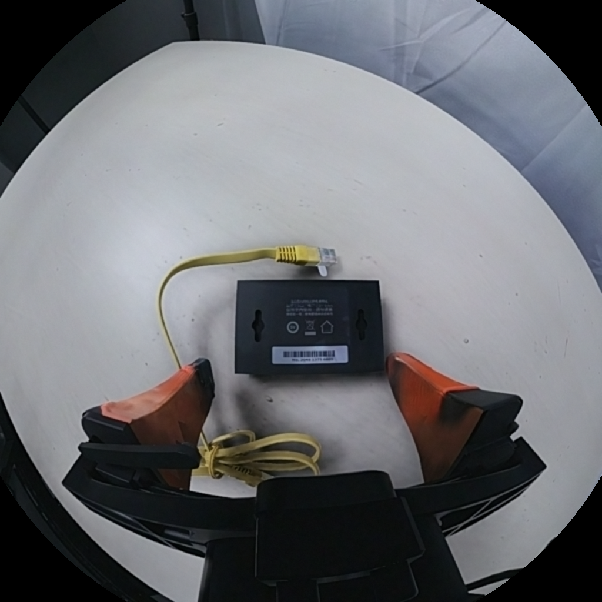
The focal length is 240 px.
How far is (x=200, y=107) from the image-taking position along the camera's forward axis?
7.93 inches

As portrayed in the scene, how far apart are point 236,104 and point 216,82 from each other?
0.289 feet

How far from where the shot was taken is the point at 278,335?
127mm

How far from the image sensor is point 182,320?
149mm

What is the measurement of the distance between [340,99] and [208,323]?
27.7cm

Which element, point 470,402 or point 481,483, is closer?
point 481,483

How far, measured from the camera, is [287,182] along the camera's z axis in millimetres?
175

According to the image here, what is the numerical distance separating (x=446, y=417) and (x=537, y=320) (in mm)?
206

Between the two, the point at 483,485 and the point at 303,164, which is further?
the point at 303,164

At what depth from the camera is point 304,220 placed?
16.7 cm

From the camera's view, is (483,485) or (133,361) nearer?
(483,485)

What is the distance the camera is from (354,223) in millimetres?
168

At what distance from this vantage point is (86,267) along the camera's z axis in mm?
155

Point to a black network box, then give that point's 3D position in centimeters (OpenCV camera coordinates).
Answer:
[352, 326], at (2.8, 1.4, 12.9)

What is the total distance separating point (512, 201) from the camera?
189mm

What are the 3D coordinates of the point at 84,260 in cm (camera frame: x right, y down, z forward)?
(-20.1, -3.8, 15.6)

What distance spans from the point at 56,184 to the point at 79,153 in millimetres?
57

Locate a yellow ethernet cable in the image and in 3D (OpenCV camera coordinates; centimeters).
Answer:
(208, 460), at (-5.2, 9.0, 10.7)

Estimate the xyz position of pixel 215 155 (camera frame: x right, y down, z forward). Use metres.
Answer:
(-0.078, -0.133, 0.181)
